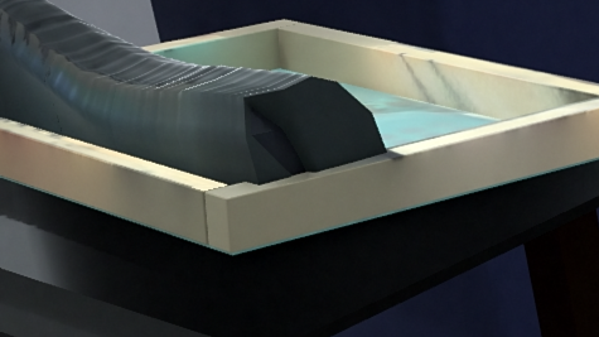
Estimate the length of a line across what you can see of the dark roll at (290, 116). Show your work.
Real size ≈ 13.1 cm
Endpoints: (179, 142), (359, 101)
Size in the image = √((359 − 179)² + (142 − 101)²) = 185 px
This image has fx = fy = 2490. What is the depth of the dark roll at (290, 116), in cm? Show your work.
Depth = focal length × real size ÷ size in the image = 2490 × 13.1 ÷ 185 = 176.3 cm
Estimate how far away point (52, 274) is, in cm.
195.4
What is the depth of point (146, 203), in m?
1.756
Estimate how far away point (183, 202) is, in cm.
171.7
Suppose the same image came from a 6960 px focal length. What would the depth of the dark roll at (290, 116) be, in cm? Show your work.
Depth = focal length × real size ÷ size in the image = 6960 × 13.1 ÷ 185 = 492.8 cm
